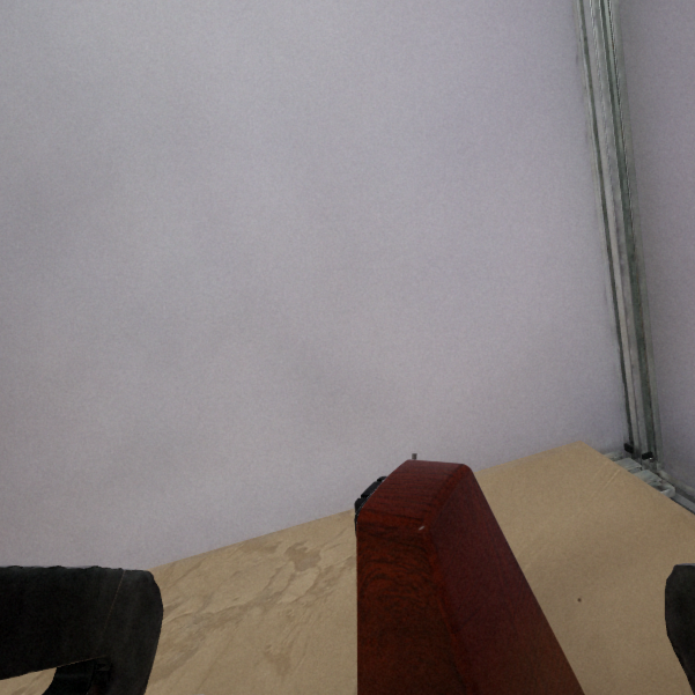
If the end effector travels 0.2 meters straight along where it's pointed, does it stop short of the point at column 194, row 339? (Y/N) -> Y.
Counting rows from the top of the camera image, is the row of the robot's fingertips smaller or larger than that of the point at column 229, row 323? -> The row number is larger for the robot's fingertips.
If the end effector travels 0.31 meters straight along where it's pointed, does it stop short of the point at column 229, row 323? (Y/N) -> Y.
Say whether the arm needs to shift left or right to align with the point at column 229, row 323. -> For the point at column 229, row 323, it's left.
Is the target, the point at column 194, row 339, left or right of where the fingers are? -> From what I can see, left.
